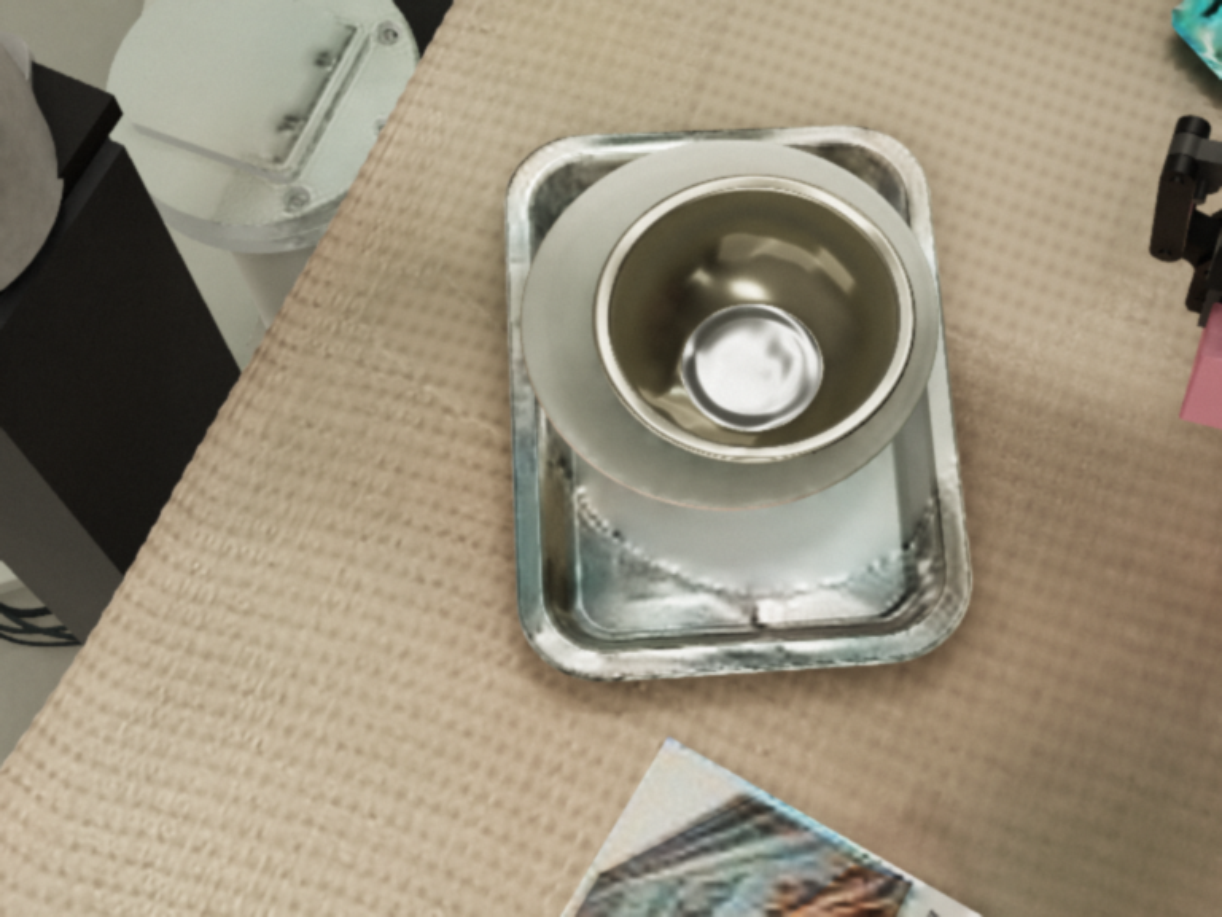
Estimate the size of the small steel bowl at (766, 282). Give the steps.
Real size ≈ 13.6 cm
Edge pixels: (612, 389), (894, 248)
Size in pixels = √((894 - 612)² + (389 - 248)²) = 315 px
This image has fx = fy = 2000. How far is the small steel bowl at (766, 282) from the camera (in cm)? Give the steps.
Depth = focal length × real size / size in pixels = 2000 × 13.6 / 315 = 86.3 cm
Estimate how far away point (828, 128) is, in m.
0.924
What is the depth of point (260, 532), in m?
0.881
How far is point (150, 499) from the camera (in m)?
1.153
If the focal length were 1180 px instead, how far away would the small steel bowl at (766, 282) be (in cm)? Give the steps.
Depth = focal length × real size / size in pixels = 1180 × 13.6 / 315 = 50.9 cm
